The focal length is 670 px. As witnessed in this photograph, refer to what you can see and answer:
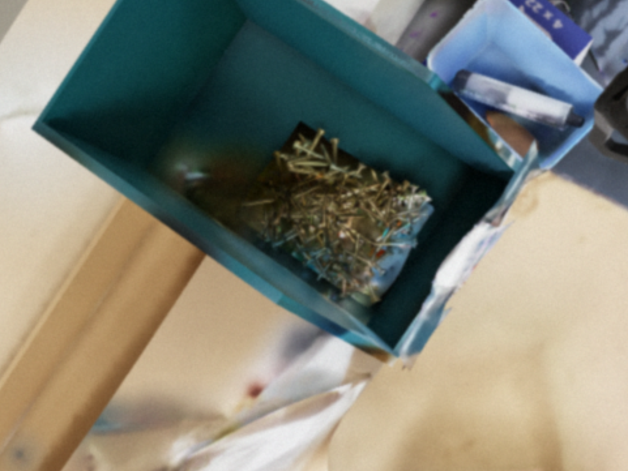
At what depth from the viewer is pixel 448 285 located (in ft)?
1.17

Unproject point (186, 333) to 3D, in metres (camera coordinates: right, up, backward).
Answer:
(-0.091, -0.071, -0.490)

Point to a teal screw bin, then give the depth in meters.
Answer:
(201, 43), 0.430 meters

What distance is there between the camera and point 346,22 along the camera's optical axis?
0.33 meters

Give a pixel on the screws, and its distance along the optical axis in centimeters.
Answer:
(311, 179), 42.1 centimeters

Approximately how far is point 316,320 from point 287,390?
15.0cm

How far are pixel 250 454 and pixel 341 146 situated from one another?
208 mm

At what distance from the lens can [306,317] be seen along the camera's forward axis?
0.33 m

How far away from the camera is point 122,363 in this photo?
570mm

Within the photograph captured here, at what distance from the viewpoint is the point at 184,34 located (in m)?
0.41

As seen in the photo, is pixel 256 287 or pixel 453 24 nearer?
pixel 256 287

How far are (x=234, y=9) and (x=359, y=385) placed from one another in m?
0.26

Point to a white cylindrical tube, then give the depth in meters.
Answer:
(498, 95), 0.455 meters

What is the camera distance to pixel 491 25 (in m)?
0.46

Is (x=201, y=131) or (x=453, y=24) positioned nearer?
(x=201, y=131)

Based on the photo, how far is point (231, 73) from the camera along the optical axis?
45.6 centimetres

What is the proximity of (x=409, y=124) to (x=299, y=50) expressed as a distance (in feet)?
0.28

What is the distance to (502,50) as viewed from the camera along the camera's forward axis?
0.48 m

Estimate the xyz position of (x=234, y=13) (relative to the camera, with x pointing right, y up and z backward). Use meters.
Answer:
(-0.049, 0.138, -0.441)

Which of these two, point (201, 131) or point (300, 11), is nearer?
point (300, 11)
